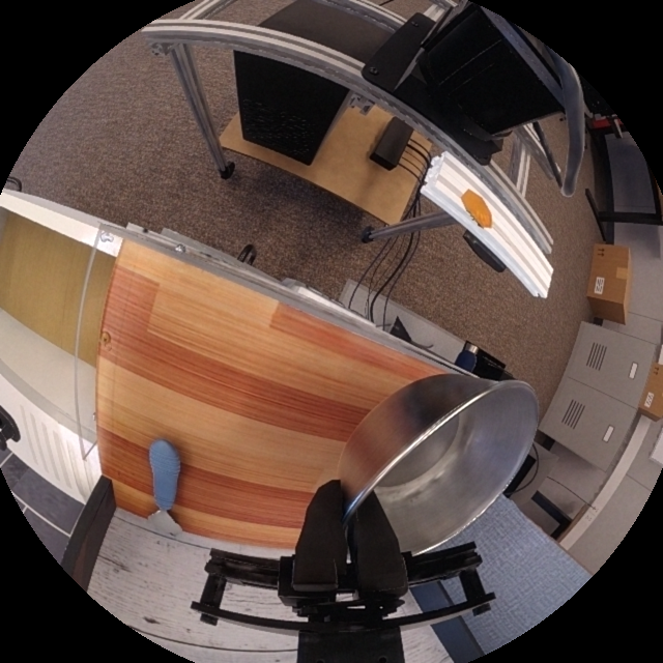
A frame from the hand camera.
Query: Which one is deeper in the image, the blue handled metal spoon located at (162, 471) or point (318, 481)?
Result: Point (318, 481).
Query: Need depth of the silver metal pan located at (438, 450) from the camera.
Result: 13.4 cm.
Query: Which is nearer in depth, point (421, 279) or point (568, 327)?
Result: Point (421, 279).
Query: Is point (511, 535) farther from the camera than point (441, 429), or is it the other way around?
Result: Point (511, 535).
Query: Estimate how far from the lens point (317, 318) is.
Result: 13.9 cm.
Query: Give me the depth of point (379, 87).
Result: 11.5 cm.
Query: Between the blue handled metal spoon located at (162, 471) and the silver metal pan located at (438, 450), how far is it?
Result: 18.8 cm.
